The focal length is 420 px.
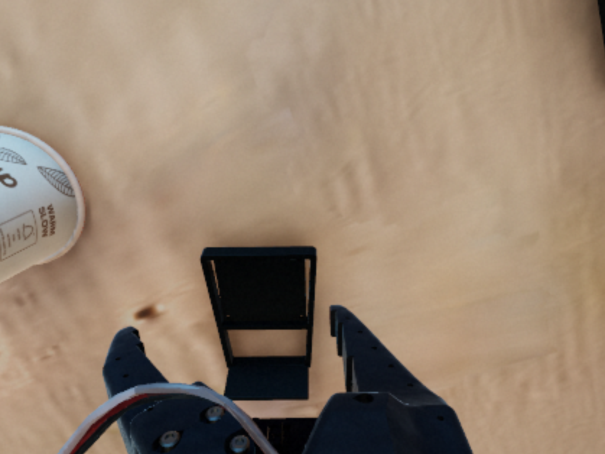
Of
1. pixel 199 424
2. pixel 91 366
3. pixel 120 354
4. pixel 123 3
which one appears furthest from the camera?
pixel 91 366

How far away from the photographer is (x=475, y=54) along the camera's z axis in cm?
15.9

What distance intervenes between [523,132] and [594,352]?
0.122m

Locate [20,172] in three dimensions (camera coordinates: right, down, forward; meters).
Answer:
(-0.105, -0.020, 0.157)

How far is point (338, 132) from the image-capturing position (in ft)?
0.561

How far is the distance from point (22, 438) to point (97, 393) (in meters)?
0.055

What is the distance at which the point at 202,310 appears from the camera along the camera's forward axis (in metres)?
0.203

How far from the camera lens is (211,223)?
187 mm

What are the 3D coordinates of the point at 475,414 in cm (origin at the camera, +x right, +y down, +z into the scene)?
(9.3, 10.0, 22.4)

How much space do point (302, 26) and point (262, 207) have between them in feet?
0.246

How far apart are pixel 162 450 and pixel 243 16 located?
14.3cm

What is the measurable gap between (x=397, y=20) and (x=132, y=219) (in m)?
0.138

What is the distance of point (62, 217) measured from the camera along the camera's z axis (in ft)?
0.567

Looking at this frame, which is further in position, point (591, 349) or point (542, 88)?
point (591, 349)

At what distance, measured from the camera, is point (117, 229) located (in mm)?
188

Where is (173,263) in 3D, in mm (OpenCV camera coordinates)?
(-59, 17, 194)

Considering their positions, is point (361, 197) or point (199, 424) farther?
point (361, 197)

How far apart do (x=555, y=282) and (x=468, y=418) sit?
0.087 metres

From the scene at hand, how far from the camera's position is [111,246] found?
19.2 centimetres

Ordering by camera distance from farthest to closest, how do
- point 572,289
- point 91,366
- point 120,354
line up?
point 91,366 → point 572,289 → point 120,354

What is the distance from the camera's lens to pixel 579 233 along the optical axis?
0.609 ft

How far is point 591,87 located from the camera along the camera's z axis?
0.163 meters

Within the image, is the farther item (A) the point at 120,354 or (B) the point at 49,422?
(B) the point at 49,422
